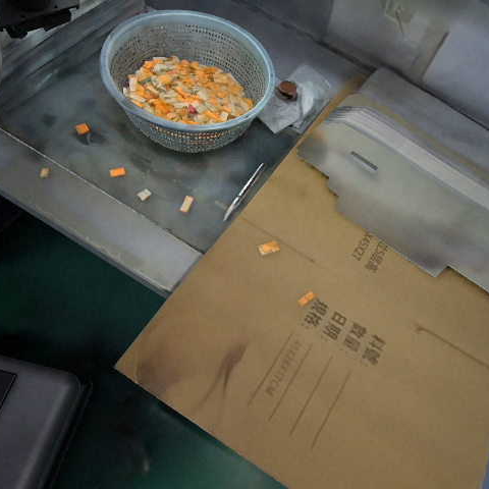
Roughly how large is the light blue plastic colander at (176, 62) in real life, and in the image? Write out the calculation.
True size ≈ 26.0 cm
Edges: (131, 17), (244, 130)
Apparent size = sqrt((244 - 131)^2 + (130 - 17)^2) = 160 px
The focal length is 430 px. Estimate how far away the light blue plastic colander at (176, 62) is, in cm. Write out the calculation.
Depth = focal length * true size / apparent size = 430 * 26.0 / 160 = 69.9 cm
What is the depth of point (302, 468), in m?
0.51
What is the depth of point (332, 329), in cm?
59.3
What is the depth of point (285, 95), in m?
0.78
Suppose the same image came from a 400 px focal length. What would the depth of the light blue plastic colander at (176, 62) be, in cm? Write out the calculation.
Depth = focal length * true size / apparent size = 400 * 26.0 / 160 = 65.0 cm
